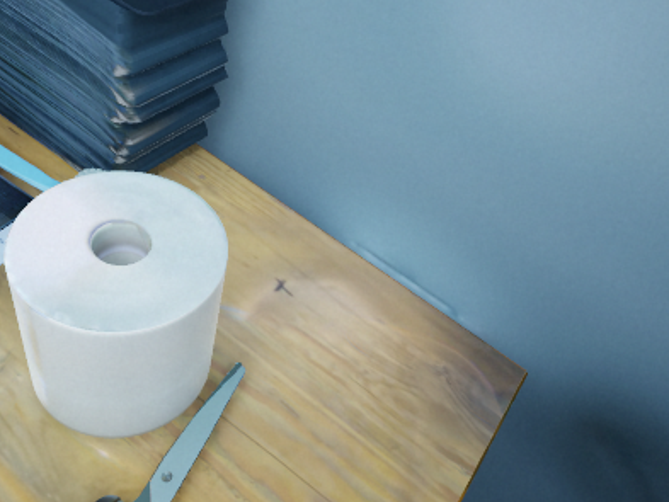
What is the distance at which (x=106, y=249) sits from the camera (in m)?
0.309

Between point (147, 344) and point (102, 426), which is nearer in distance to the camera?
point (147, 344)

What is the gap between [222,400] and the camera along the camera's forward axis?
35.8cm

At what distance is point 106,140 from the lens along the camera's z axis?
0.412m

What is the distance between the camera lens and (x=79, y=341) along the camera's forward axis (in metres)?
0.263

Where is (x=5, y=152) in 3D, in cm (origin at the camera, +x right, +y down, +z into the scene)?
(-24.7, -7.3, 43.8)

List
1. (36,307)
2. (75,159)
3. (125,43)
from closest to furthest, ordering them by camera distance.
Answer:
(36,307) < (125,43) < (75,159)

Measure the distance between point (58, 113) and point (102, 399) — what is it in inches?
9.25

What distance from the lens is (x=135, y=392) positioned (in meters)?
0.301

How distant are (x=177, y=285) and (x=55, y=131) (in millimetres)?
229

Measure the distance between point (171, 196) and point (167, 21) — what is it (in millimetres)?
126

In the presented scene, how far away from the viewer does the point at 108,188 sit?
0.312 meters

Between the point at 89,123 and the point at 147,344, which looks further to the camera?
the point at 89,123

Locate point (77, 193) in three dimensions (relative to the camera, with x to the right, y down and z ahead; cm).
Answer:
(-13.4, -3.0, 30.4)

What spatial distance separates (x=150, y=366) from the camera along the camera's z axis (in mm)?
289

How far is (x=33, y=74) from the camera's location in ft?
1.377

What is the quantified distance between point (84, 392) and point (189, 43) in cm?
23.1
